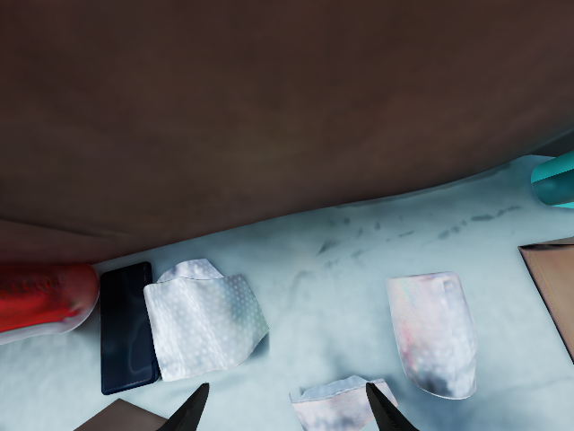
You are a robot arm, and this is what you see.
camera range to the black phone near (128, 365):
25.8cm
viewer distance to the bubble wrap sheet near (228, 318):
22.3cm
camera-nearest of the red bottle near (63, 301) and the surface at (91, 327):
the red bottle near (63, 301)
